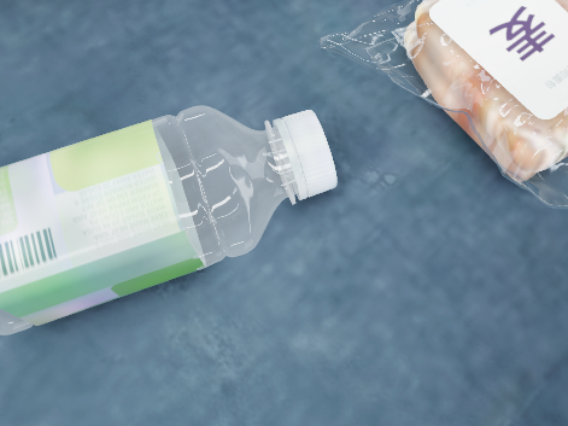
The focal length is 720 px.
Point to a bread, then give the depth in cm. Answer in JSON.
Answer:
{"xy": [555, 108], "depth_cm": 29.1}

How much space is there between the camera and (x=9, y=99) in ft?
1.17

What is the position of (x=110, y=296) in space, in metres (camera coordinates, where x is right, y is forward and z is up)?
(-0.070, 0.305, -0.034)

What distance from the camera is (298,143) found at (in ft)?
0.95

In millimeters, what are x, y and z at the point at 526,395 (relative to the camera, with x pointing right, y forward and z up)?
(100, 295, -75)

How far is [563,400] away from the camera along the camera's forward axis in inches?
11.53

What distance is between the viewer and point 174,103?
0.35m

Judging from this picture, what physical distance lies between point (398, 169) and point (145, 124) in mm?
117

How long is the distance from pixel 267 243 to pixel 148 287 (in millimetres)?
54

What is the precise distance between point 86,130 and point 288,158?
0.369ft

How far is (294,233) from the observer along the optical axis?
324 millimetres

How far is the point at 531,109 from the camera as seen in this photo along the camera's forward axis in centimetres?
29.2

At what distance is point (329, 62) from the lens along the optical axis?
0.35 meters

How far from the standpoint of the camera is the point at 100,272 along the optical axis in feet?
0.91
